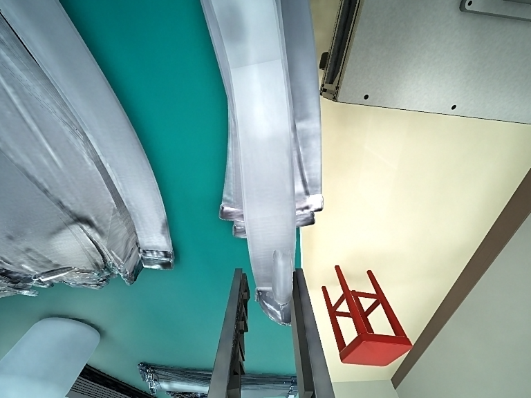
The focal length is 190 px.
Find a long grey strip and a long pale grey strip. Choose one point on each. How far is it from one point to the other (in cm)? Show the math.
Long grey strip: at (301, 53), depth ≈ 8.5 cm
Long pale grey strip: at (250, 59), depth ≈ 7.8 cm
Offset in the image plane ≈ 2.3 cm
Depth offset = 8.5 − 7.8 = 0.7 cm
Straight-line distance = √(offset in the image plane² + depth offset²) = √(2.3² + 0.7²) = 2.4 cm
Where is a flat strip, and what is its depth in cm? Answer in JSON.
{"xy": [119, 137], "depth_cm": 10.1}
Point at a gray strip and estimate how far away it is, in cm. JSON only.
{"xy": [212, 30], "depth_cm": 7.5}
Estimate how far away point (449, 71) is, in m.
0.394
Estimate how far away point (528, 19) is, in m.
0.344
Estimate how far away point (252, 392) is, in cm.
29.2
